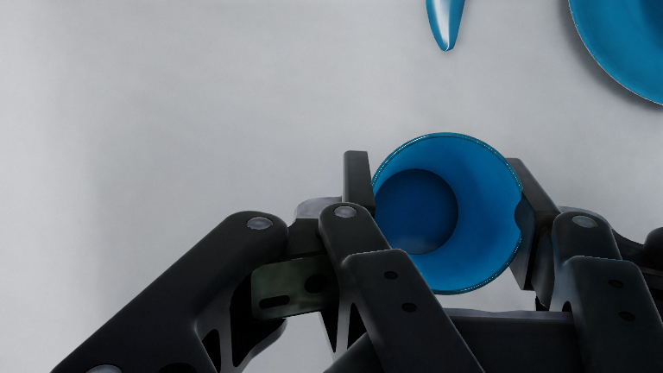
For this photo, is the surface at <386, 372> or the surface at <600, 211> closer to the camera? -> the surface at <386, 372>
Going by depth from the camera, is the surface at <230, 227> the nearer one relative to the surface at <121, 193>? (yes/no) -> yes
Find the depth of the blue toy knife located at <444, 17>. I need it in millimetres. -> around 228 millimeters
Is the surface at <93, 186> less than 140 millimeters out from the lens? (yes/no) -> no
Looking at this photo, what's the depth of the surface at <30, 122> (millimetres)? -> around 228 millimeters
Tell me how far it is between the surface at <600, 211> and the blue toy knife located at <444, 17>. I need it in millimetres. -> around 98 millimeters
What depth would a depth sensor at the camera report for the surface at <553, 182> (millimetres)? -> around 227 millimeters
